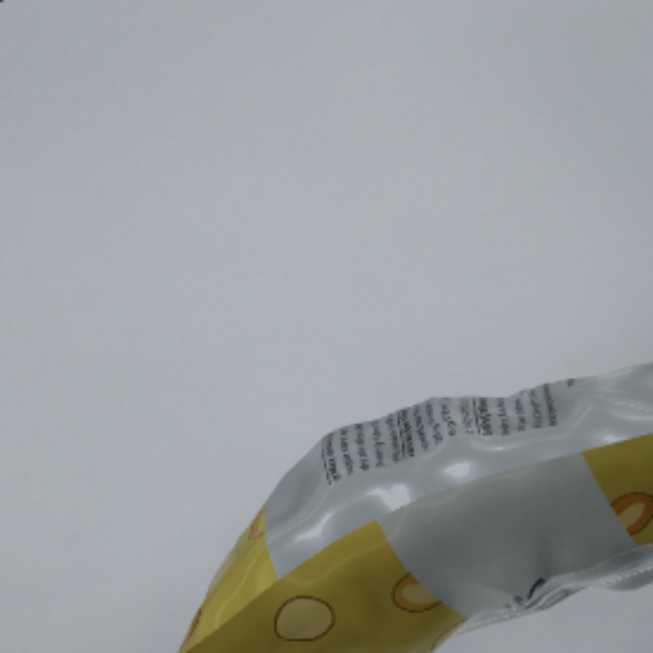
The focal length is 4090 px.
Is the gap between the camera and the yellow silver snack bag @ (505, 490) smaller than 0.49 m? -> Nope
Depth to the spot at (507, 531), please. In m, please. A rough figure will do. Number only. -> 1.1
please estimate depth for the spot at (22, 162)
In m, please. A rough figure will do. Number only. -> 1.6
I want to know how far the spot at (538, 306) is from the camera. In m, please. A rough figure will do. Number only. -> 1.6
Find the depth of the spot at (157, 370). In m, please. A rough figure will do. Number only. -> 1.6
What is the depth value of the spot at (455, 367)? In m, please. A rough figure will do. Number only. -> 1.6
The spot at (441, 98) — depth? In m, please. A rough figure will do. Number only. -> 1.7
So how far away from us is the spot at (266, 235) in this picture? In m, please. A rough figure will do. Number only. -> 1.6
